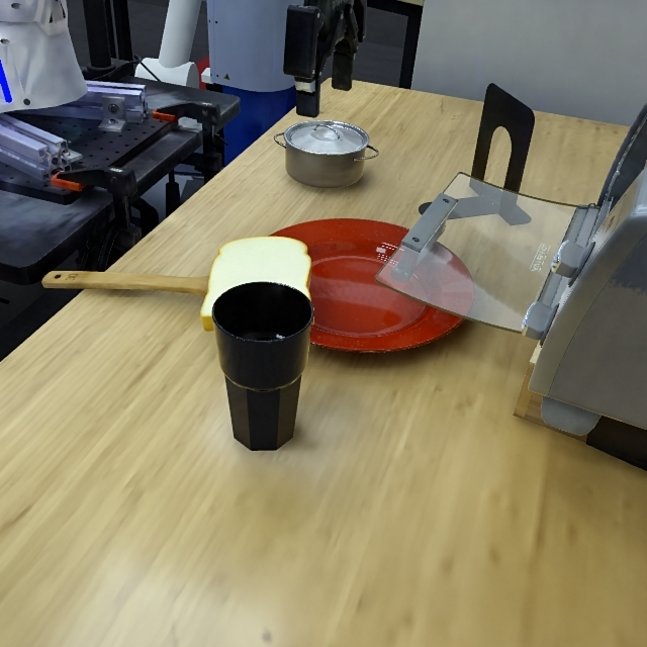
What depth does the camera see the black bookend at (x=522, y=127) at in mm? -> approx. 852 mm
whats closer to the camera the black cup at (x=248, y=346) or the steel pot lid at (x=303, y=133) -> the black cup
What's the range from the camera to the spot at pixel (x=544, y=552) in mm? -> approx. 518 mm
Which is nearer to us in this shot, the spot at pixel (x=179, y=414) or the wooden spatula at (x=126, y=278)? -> the spot at pixel (x=179, y=414)
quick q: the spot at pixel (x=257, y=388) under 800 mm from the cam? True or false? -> true
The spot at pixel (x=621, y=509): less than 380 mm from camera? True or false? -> false
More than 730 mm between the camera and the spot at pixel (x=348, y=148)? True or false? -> true
